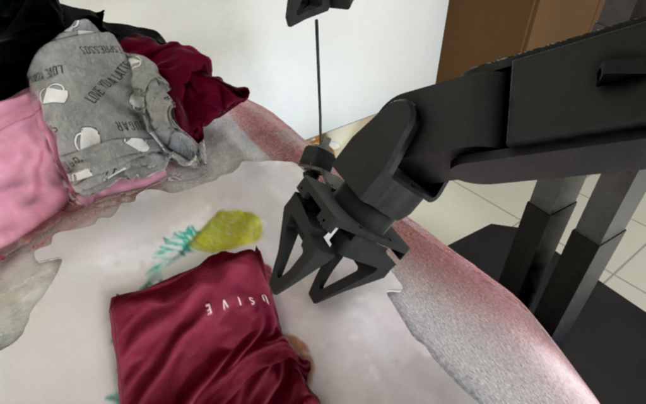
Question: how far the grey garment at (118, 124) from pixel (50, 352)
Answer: approximately 0.277 metres

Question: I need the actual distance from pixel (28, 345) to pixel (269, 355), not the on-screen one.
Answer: approximately 0.240 metres

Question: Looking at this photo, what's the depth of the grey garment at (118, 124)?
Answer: approximately 0.555 metres

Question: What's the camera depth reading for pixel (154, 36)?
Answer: approximately 0.715 metres

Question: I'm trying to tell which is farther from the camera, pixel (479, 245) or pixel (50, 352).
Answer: pixel (479, 245)

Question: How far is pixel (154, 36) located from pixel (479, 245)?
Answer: approximately 0.972 metres

